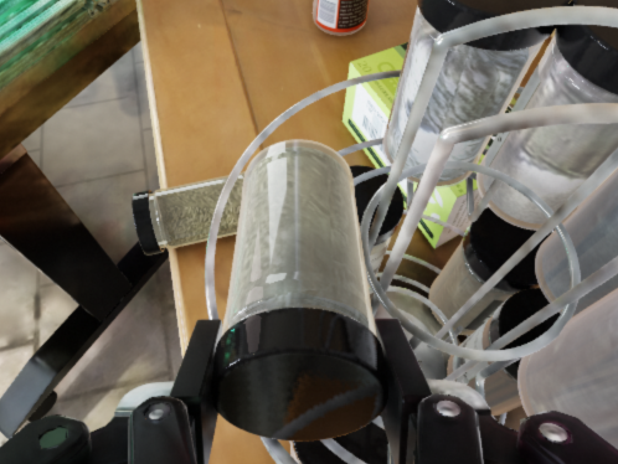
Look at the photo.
**Is the separation between the wire spice rack at pixel <431, 359> and the camera under 200 mm?**
no

**How far is the surface at <271, 439> from me, looking through this camera?**
141 mm

**Please give distance of the surface at <202, 129> from the wire spice rack at pixel <431, 359>.**
252 mm

**How far into the scene is the surface at <68, 354>, counting from the camera?**
1047 mm

**Can you tell if the surface at <32, 19> is more than 250 mm away from the camera?**
yes

**Compare the depth of the surface at <66, 300> and the surface at <490, 123>; which is closer to the camera?**
the surface at <490, 123>

